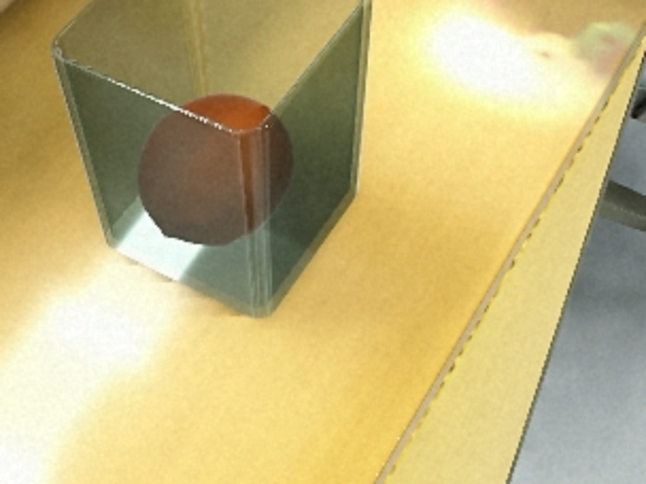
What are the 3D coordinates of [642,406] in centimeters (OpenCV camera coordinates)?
(40.4, 20.9, 140.6)

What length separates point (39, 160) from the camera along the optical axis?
1.083 ft

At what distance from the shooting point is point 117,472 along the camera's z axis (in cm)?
26.8

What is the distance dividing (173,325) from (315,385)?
4.3cm

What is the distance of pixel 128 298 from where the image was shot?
0.299 meters

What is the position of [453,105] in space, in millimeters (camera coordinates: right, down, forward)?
(41, -43, 343)

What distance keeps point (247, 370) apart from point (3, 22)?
0.166 m

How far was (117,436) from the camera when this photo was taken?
27.4 centimetres

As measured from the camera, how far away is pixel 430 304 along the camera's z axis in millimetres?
298

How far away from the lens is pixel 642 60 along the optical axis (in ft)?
1.290

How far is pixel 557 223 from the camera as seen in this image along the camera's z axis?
37.1 centimetres

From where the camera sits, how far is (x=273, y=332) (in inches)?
11.54

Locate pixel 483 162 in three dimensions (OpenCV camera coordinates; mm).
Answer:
(48, -24, 329)

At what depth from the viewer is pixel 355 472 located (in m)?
0.269
